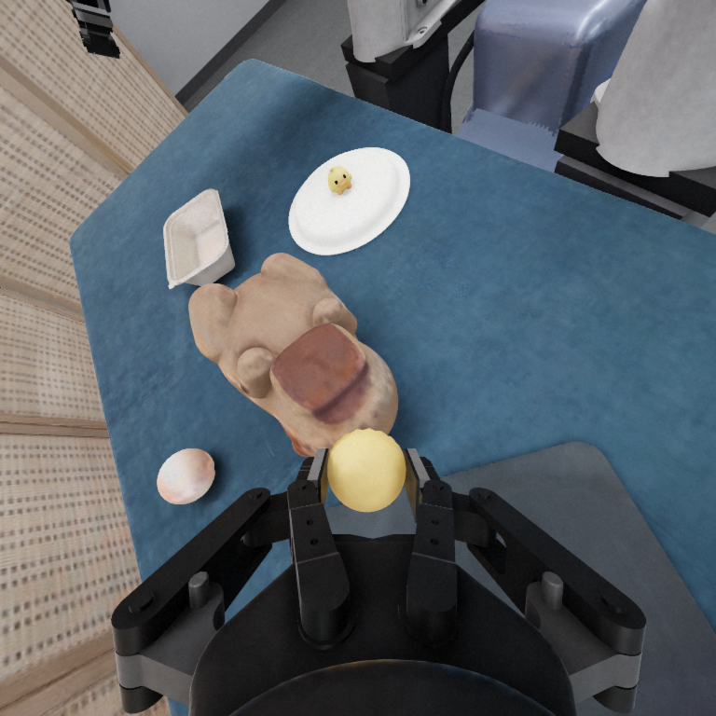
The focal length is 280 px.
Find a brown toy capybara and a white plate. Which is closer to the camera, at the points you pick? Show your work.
Brown toy capybara: at (264, 357), depth: about 21.4 cm
White plate: at (323, 212), depth: about 41.2 cm
Depths: 21.4 < 41.2
Closer: brown toy capybara
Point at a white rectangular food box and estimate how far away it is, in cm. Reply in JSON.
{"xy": [200, 259], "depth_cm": 51.2}
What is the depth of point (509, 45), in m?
0.419
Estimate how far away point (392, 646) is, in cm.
6.3
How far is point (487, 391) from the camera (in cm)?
27.4
